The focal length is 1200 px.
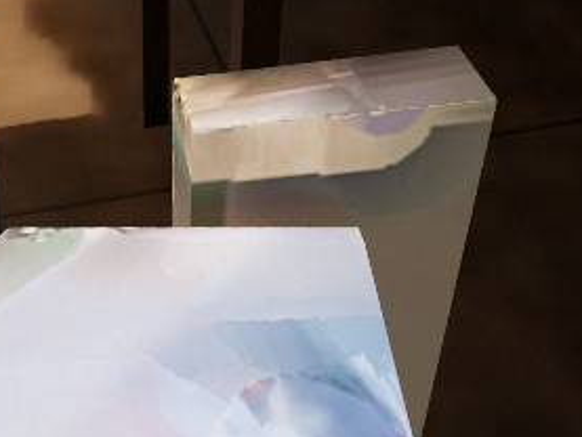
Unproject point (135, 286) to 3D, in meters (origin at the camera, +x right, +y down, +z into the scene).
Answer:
(-0.078, 0.034, 0.603)

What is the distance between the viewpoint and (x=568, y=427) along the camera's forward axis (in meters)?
1.123

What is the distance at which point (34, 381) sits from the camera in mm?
558

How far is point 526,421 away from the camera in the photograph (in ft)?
3.686

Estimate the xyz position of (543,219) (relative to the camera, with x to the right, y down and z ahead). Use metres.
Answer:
(0.259, -0.001, 1.314)

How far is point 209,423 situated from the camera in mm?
539

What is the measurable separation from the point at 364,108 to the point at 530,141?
0.781m

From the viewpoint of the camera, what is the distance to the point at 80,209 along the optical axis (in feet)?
4.177

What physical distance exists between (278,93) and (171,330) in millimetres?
157

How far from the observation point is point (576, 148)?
55.21 inches

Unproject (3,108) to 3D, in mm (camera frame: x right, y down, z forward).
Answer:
(-338, -129, 1386)

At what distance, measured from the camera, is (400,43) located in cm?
152.9

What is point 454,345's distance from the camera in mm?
1180

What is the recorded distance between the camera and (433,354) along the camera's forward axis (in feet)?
2.692
